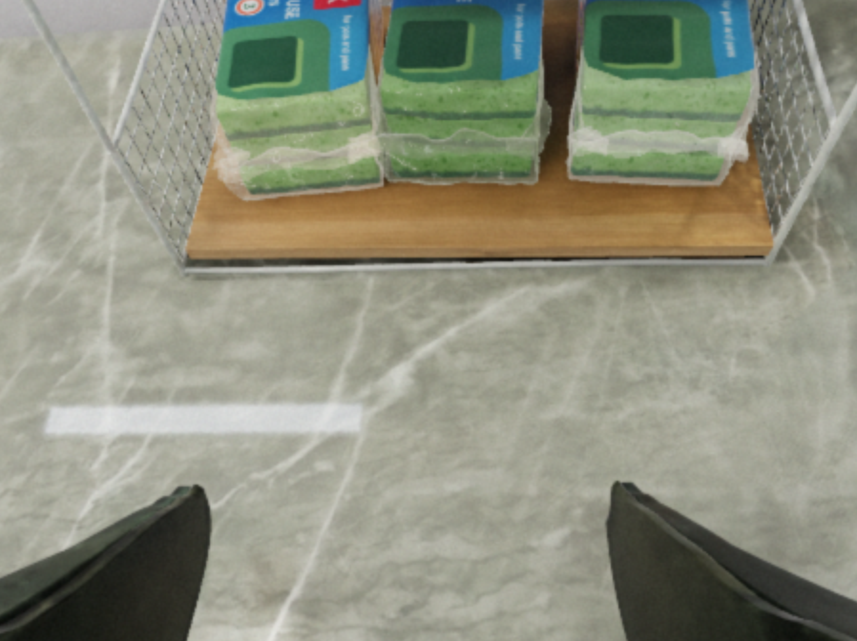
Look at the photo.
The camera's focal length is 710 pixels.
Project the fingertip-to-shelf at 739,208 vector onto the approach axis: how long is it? about 219 millimetres
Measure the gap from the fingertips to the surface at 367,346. about 215 millimetres
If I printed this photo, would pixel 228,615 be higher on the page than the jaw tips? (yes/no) no
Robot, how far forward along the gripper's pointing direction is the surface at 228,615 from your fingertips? about 42 millimetres
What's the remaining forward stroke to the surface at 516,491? about 90 millimetres
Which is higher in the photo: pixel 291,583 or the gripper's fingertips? the gripper's fingertips
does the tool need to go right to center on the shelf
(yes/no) yes
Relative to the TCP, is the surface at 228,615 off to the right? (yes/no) no
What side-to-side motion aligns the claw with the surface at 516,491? right 45 millimetres
